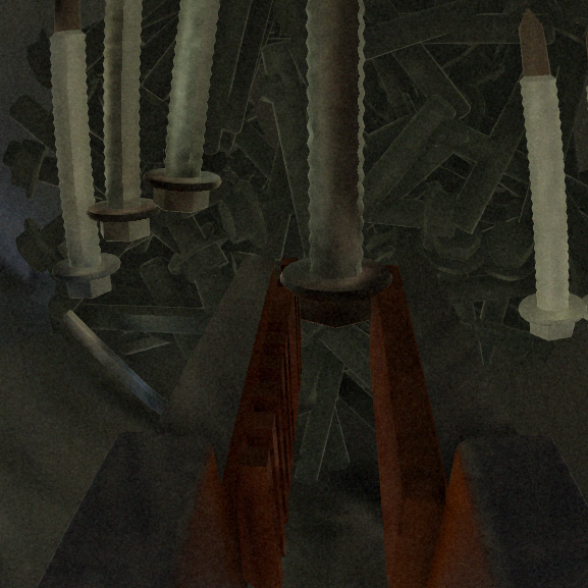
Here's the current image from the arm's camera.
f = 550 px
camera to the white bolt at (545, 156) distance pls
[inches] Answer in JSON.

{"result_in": 3.1}

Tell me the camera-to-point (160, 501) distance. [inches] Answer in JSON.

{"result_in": 1.1}

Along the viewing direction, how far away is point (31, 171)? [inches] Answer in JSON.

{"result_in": 3.6}

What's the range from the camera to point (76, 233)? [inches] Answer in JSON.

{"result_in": 3.5}

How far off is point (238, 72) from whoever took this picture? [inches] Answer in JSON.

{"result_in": 3.4}

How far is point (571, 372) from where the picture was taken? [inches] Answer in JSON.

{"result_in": 4.2}

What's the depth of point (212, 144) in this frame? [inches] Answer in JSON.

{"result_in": 3.5}

